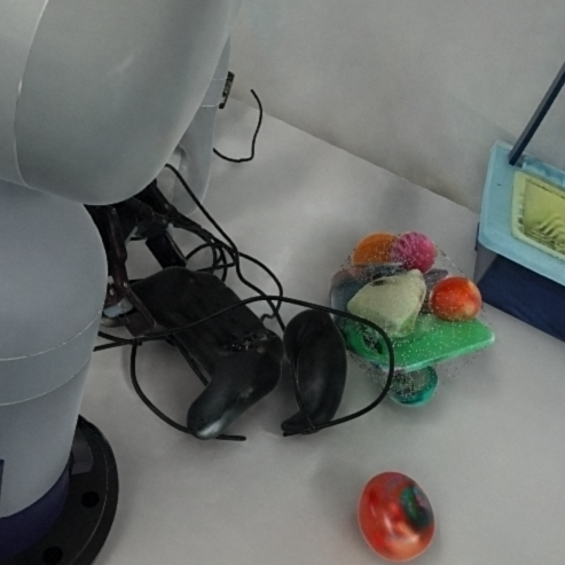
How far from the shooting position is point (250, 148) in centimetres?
86.5

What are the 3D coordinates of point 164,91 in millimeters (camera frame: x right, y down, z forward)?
(-38, -61, 209)

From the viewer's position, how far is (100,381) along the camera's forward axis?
520 millimetres

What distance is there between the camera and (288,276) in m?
0.690

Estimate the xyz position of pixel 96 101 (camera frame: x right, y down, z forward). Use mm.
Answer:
(-55, -54, 196)

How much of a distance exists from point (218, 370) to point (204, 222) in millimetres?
242

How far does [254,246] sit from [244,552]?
0.337m

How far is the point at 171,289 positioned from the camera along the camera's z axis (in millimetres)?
540

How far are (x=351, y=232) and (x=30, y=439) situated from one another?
20.87 inches

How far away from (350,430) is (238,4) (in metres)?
0.370

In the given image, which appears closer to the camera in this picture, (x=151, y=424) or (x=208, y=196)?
(x=151, y=424)

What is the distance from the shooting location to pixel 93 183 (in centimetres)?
21.8

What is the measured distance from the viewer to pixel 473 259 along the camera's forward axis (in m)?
0.845

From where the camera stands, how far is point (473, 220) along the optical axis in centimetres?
92.7

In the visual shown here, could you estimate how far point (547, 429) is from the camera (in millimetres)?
645

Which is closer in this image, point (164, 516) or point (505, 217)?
point (164, 516)

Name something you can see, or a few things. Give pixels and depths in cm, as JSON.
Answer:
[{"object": "black game controller", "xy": [242, 343], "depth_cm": 52.6}, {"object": "red toy tomato", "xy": [394, 509], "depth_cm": 46.2}, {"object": "toy dish rack", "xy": [556, 226], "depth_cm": 84.8}]

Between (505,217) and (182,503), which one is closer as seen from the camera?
(182,503)
